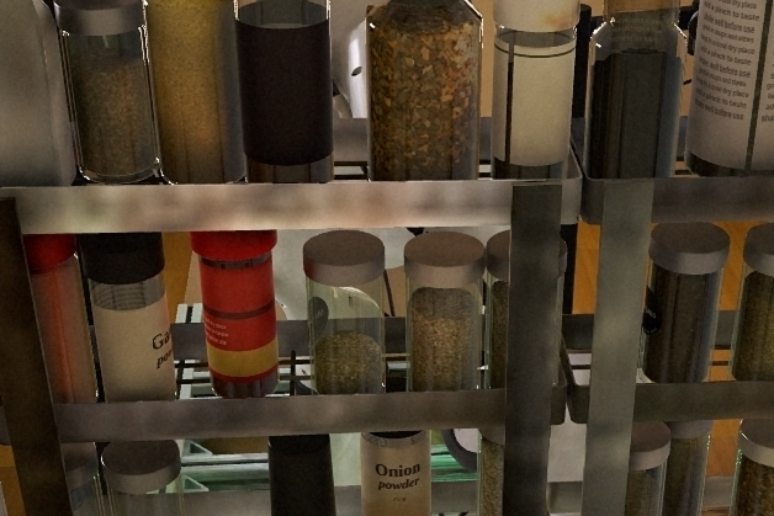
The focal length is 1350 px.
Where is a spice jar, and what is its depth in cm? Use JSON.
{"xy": [349, 367], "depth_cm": 72.7}
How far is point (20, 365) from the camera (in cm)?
69.4
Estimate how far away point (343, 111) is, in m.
1.169
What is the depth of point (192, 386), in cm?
187.2
